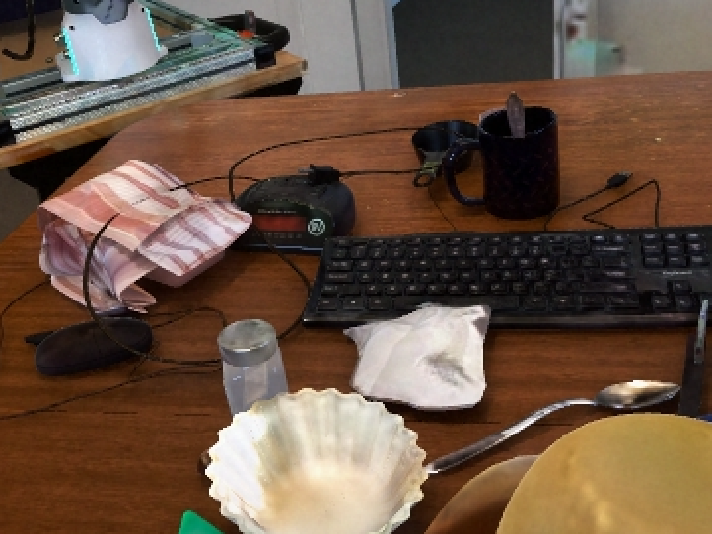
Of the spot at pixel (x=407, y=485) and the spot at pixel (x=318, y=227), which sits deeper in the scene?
My answer is the spot at pixel (x=318, y=227).
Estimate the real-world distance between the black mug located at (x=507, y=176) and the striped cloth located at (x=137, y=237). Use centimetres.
37.9 centimetres
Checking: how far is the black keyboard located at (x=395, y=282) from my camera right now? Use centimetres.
Roughly 84.6 centimetres.
